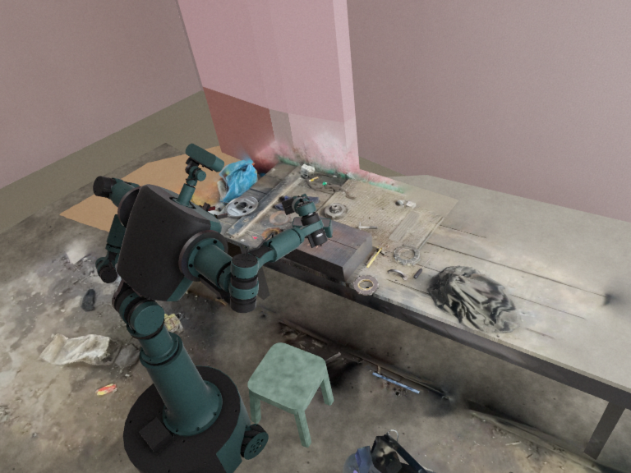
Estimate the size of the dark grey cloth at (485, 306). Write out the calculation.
Physical size ≈ 38.4 cm
Edges: (433, 275), (519, 327)
Size in pixels = √((519 − 433)² + (327 − 275)²) = 100 px
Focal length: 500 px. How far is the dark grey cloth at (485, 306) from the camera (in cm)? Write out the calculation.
Depth = focal length × physical size ÷ size in pixels = 500 × 38.4 ÷ 100 = 192.0 cm
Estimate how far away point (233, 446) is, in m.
2.004
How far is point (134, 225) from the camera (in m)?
1.599
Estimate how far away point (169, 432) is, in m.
2.012
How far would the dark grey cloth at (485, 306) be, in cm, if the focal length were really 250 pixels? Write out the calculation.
Depth = focal length × physical size ÷ size in pixels = 250 × 38.4 ÷ 100 = 96.0 cm
